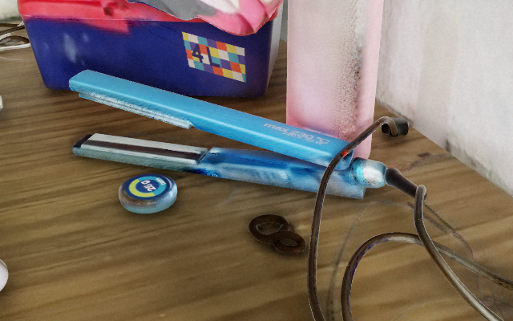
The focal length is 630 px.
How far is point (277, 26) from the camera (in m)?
0.704
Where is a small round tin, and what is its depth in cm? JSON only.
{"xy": [136, 188], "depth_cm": 47.9}
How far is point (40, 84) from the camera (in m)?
0.705
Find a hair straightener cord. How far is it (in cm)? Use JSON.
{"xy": [345, 289], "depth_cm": 34.3}
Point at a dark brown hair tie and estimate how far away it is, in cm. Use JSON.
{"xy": [298, 249], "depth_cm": 42.3}
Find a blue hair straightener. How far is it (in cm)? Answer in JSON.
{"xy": [302, 168], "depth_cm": 48.9}
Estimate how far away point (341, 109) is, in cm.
48.9
